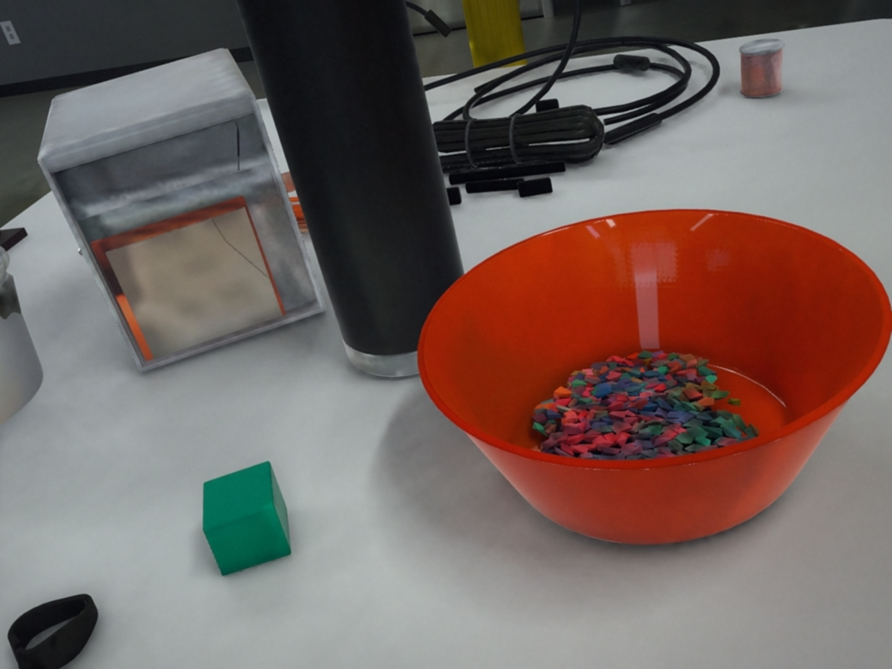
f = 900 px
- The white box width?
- 0.114 m
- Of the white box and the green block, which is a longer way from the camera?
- The white box
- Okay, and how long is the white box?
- 0.172 m
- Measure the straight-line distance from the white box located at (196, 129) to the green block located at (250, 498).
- 0.209 m
